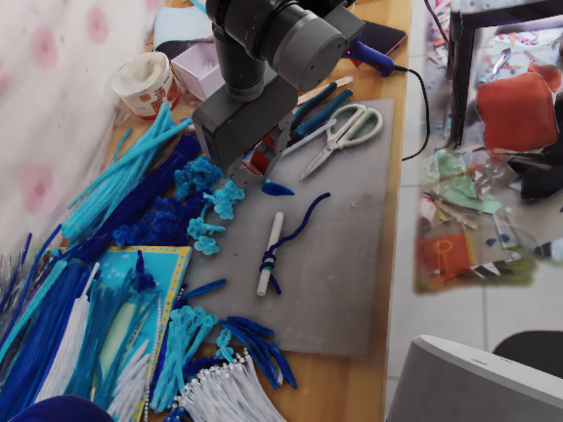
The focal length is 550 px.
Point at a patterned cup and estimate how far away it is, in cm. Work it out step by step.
Pixel: (151, 75)
Opposite edges: (123, 100), (171, 73)
Size in the image = √((171 - 123)² + (100 - 73)²) = 55 px
Physical size ≈ 10.7 cm
Distance = focal length · physical size / size in the image = 550 · 10.7 / 55 = 107.0 cm
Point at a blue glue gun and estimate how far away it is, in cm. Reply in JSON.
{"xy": [384, 66], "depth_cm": 92.5}
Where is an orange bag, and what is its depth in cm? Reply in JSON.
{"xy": [521, 105], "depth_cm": 153.3}
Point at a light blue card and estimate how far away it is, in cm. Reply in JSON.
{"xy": [112, 269], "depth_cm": 87.7}
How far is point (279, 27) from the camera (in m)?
0.470
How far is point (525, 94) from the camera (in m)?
1.542
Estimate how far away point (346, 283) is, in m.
0.739
